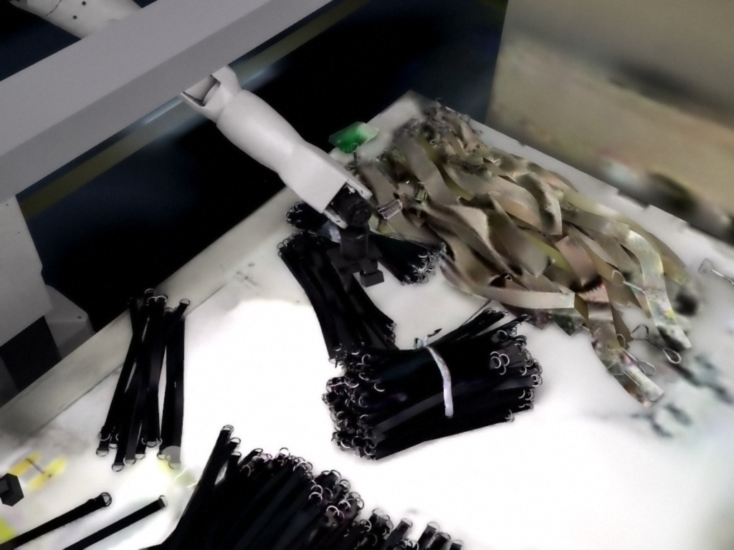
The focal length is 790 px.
* **the surface at 399,468 range from camera:** 4.9 feet
* **closest between the surface at 81,27 and the surface at 535,266:** the surface at 81,27
* **spatial distance the surface at 634,218 to the black strap located at 21,540:** 5.0 feet
